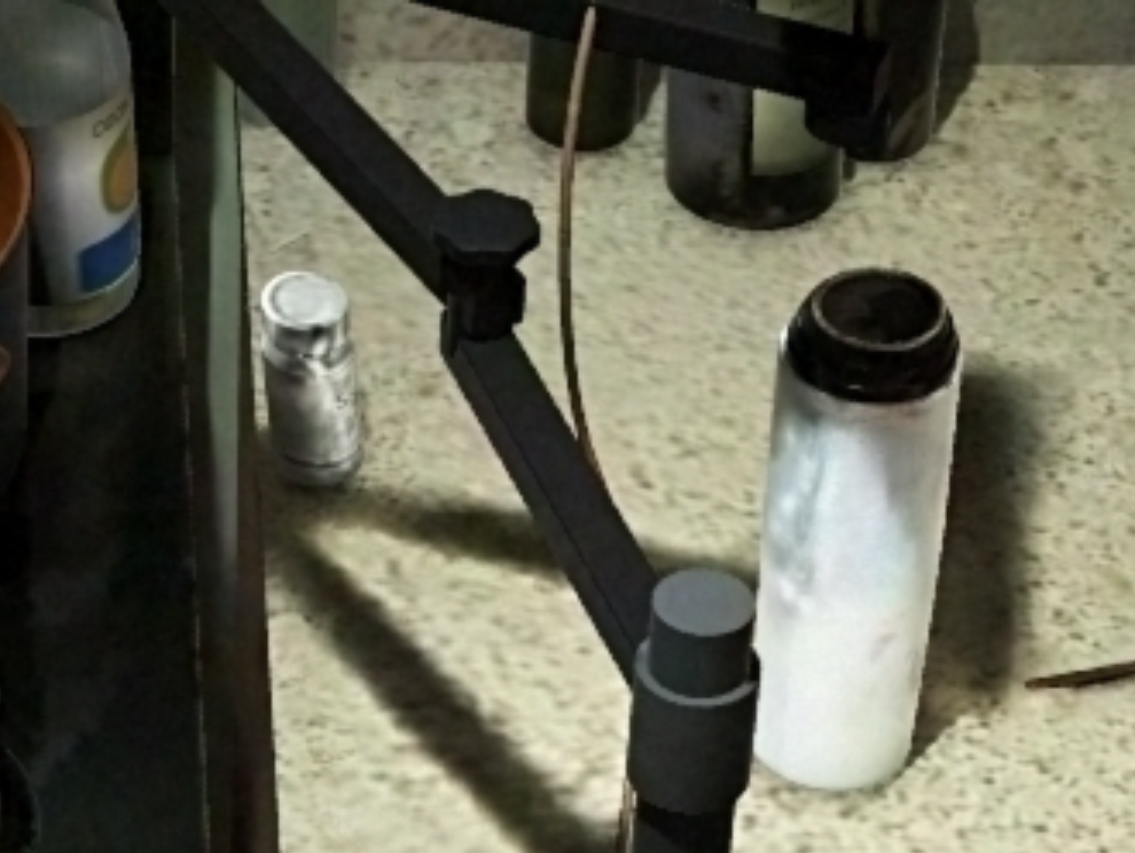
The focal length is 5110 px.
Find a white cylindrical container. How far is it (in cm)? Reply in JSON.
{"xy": [882, 493], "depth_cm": 199.6}
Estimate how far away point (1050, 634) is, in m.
2.19
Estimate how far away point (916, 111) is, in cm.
243.3
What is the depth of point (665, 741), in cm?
156.0
